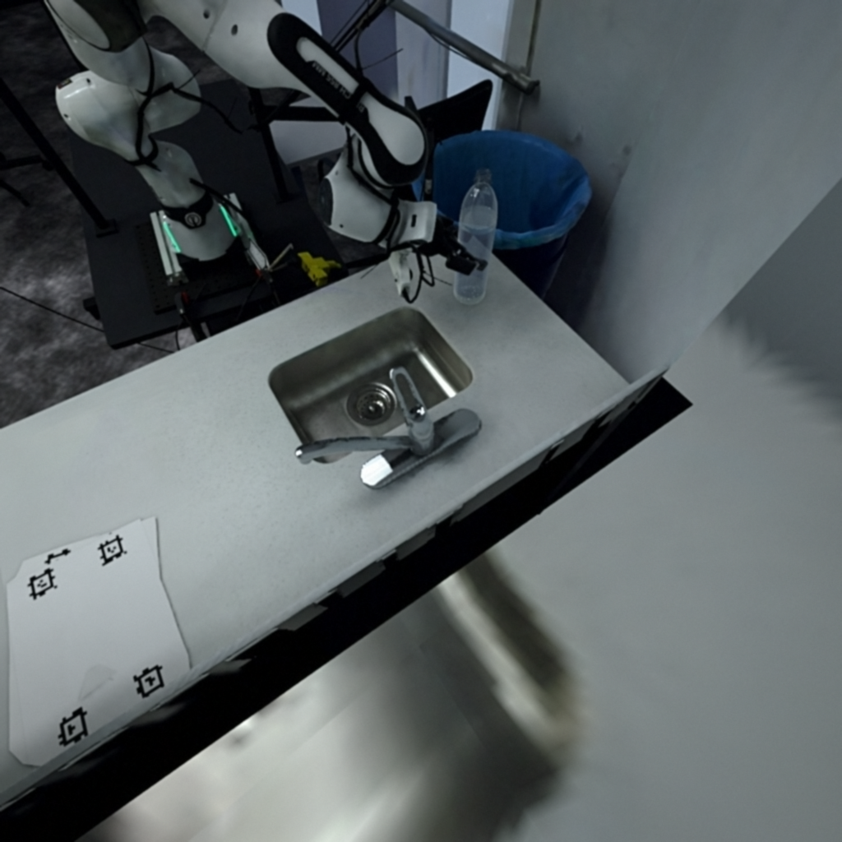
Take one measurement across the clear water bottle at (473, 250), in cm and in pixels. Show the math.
Actual span ≈ 27.8 cm
Edge pixels: (467, 304), (484, 167)
Span in the image = √((484 - 467)² + (304 - 167)²) = 138 px
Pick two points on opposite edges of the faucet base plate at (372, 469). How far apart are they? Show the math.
Actual span ≈ 25.5 cm
Edge pixels: (362, 481), (476, 414)
Span in the image = √((476 - 362)² + (481 - 414)²) = 132 px
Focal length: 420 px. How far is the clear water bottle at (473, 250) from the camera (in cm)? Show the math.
Distance = focal length × actual span / span in the image = 420 × 27.8 / 138 = 84.6 cm
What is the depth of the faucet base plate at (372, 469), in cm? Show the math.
Distance = focal length × actual span / span in the image = 420 × 25.5 / 132 = 81.1 cm
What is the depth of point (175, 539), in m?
0.708
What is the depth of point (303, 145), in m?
1.986
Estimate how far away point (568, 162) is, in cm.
130.8
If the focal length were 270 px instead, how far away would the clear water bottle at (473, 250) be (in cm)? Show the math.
Distance = focal length × actual span / span in the image = 270 × 27.8 / 138 = 54.4 cm
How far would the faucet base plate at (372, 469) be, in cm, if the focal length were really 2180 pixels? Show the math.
Distance = focal length × actual span / span in the image = 2180 × 25.5 / 132 = 421.1 cm
